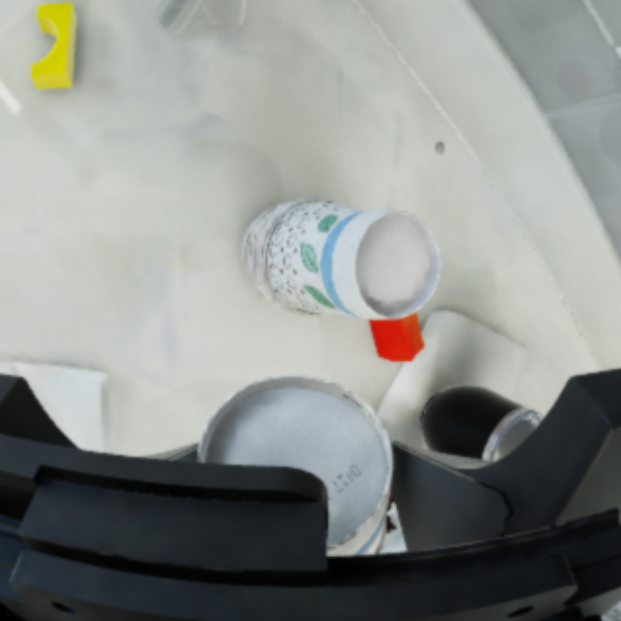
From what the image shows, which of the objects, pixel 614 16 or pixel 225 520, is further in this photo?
pixel 614 16

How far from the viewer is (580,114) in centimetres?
32.1

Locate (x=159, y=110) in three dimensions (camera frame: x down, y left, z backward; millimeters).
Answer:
(-157, 122, -326)

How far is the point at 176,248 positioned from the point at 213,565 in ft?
1.107

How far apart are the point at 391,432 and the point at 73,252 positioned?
34.2cm

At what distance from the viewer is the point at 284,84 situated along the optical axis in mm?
363

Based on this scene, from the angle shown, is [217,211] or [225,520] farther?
[217,211]

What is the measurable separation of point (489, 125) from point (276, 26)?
9.11 inches

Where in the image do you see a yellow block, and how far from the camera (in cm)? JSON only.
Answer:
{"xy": [61, 53], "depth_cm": 26.0}

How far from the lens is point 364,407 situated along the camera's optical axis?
0.478 ft

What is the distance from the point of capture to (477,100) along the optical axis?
0.390 m

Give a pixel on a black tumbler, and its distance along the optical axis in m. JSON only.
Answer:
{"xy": [452, 411], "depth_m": 0.413}

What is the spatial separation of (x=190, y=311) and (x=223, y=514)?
13.20 inches

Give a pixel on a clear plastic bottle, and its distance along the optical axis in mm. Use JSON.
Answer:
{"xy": [215, 10], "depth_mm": 279}

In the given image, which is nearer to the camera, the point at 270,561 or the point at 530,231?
the point at 270,561

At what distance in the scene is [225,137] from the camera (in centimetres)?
35.1

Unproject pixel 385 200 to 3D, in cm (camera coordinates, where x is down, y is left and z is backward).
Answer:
(-10.3, -7.1, -41.8)

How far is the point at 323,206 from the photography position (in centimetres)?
30.8

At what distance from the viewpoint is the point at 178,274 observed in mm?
354

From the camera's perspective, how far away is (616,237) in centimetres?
40.5
